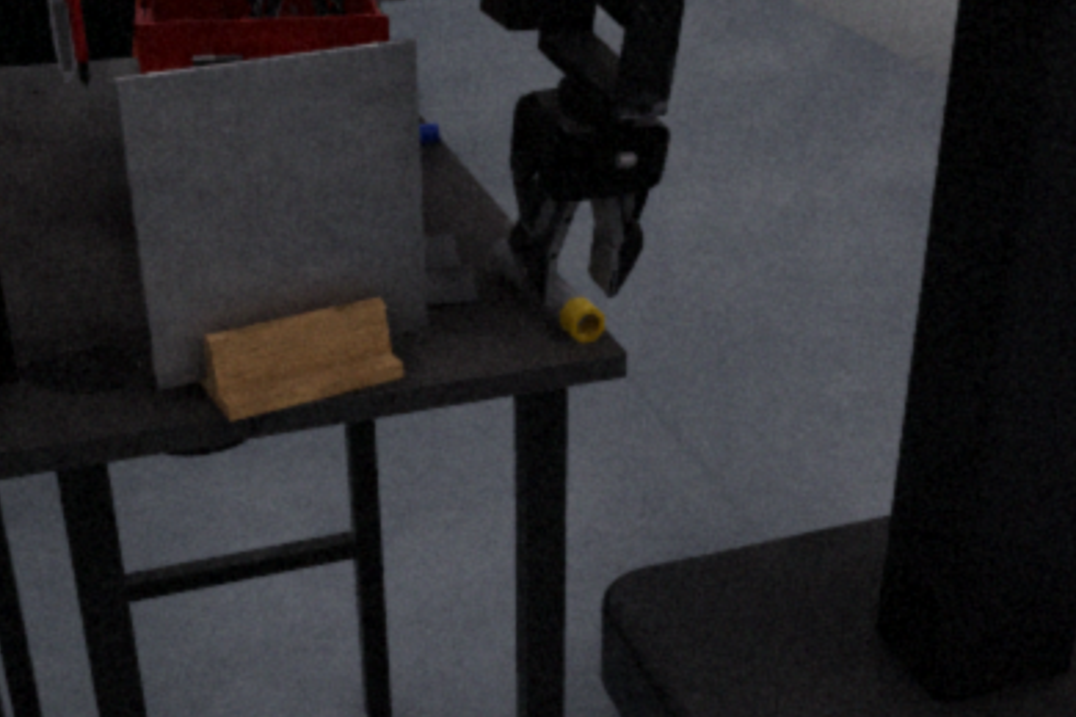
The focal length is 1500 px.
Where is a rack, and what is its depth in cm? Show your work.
Position in the image: (329, 343)
Endpoints: (287, 317), (308, 402)
Size in the image = √((308 - 287)² + (402 - 317)²) = 88 px
Real size ≈ 5.2 cm
Depth = focal length · real size / size in the image = 1500 · 5.2 / 88 = 88.6 cm
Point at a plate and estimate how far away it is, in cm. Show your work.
Position in the image: (282, 238)
Endpoints: (135, 234), (422, 195)
Size in the image = √((422 - 135)² + (234 - 195)²) = 290 px
Real size ≈ 17.3 cm
Depth = focal length · real size / size in the image = 1500 · 17.3 / 290 = 89.5 cm
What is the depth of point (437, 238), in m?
1.08
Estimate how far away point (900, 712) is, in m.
1.63
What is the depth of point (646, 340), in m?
2.89
